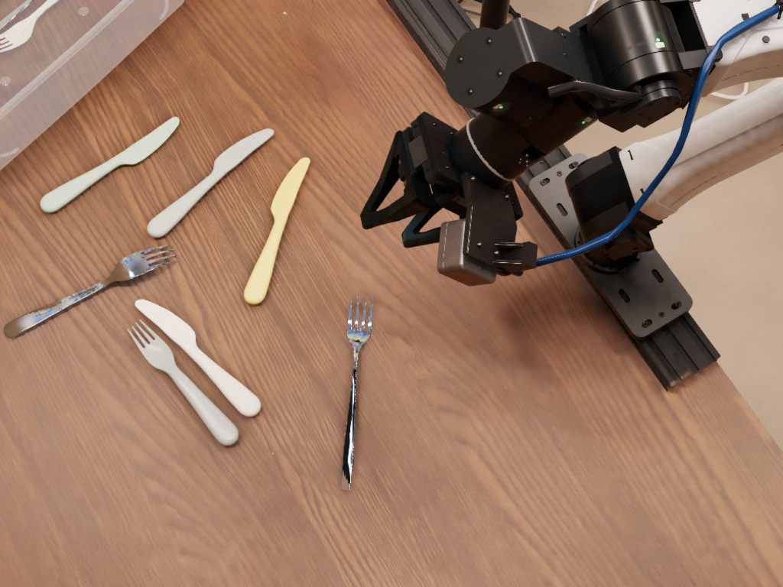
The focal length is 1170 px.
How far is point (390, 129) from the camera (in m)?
1.255
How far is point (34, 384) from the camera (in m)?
1.158
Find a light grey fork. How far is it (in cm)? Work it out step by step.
Location: (156, 348)
Edge pixels: (149, 343), (233, 444)
Span in pixels = √((233 - 149)² + (444 - 343)²) = 131 px
True span ≈ 13.7 cm
Depth = focal length × true span / span in pixels = 1170 × 13.7 / 131 = 122.4 cm
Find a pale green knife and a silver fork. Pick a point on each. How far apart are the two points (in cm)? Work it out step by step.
Pale green knife: at (58, 195), depth ≈ 122.2 cm
Silver fork: at (357, 343), depth ≈ 116.6 cm
Difference in the image plane ≈ 35.0 cm
Depth difference = 122.2 - 116.6 = 5.6 cm
Straight-line distance = √(difference in the image plane² + depth difference²) = √(35.0² + 5.6²) = 35.4 cm
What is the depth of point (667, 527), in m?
1.105
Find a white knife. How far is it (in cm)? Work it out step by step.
Location: (185, 341)
Edge pixels: (146, 300), (258, 412)
Span in pixels = √((258 - 146)² + (412 - 300)²) = 158 px
True span ≈ 16.7 cm
Depth = focal length × true span / span in pixels = 1170 × 16.7 / 158 = 123.7 cm
